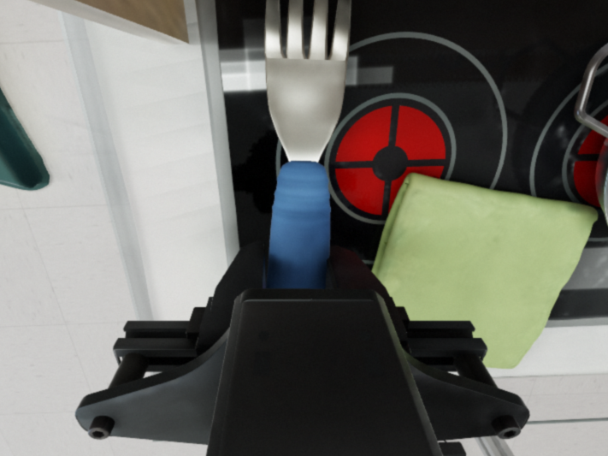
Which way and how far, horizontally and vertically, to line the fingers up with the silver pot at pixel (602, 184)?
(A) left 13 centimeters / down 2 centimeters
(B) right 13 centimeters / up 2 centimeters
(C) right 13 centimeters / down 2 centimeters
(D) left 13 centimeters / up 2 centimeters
B
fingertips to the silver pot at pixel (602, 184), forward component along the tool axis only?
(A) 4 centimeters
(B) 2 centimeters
B
